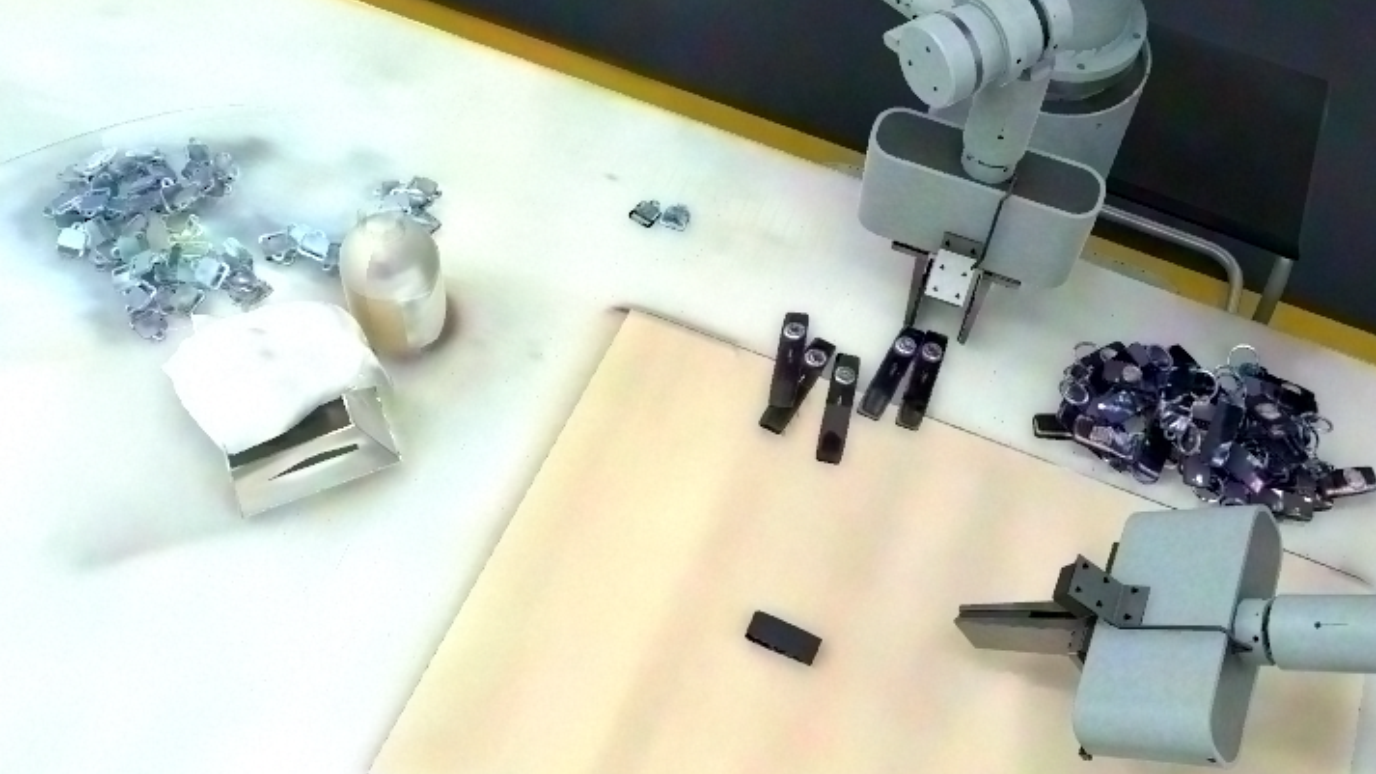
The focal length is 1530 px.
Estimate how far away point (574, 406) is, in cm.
108.0
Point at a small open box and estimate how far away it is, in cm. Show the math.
Location: (303, 435)
Endpoints: (253, 310), (318, 492)
Size in pixels = sqrt((318 - 253)**2 + (492 - 310)**2) = 193 px
Physical size ~ 12.6 cm
Distance = focal length * physical size / size in pixels = 1530 * 12.6 / 193 = 99.9 cm
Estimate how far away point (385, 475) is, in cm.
103.0
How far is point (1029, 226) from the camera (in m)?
1.013
